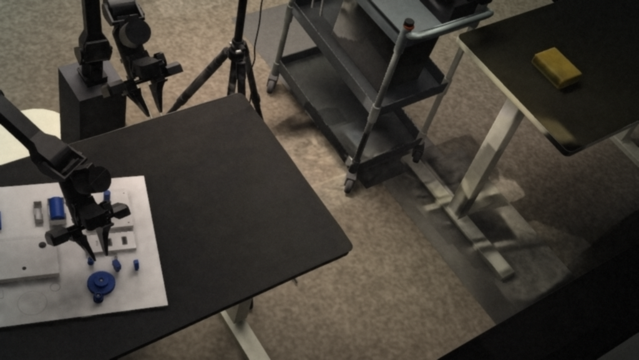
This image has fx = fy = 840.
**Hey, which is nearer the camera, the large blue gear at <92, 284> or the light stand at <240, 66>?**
the large blue gear

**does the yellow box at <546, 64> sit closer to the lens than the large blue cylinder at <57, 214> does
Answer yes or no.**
no

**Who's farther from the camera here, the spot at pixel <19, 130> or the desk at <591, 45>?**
the desk at <591, 45>

